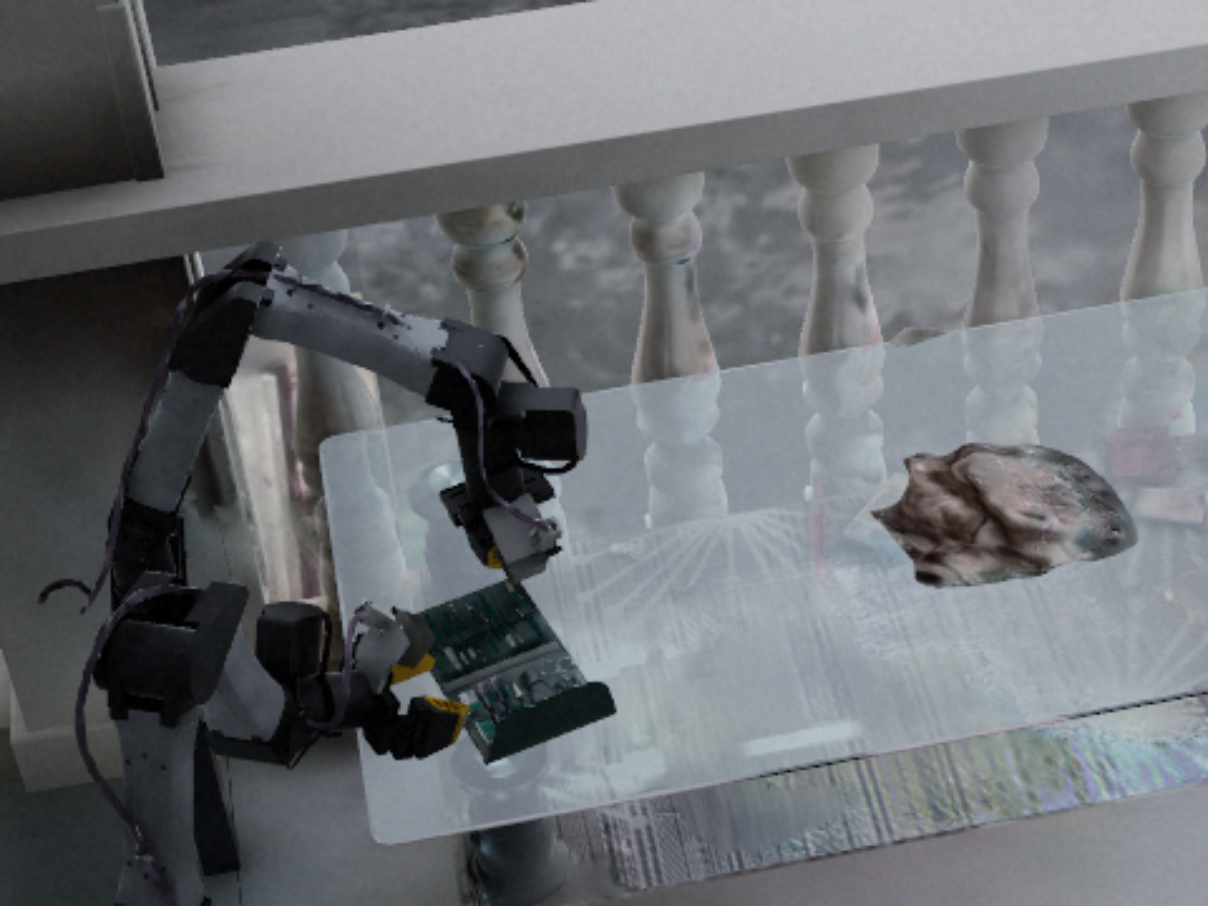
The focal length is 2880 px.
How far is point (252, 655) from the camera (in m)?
2.586
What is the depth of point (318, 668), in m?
2.738
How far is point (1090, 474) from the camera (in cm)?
307.4
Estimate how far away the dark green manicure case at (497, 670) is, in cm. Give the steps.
Physical size ≈ 13.3 cm
Edges: (442, 693), (563, 644)
Apparent size = √((563 − 442)² + (693 − 644)²) = 131 px
Distance = focal length × physical size / apparent size = 2880 × 13.3 / 131 = 292.4 cm
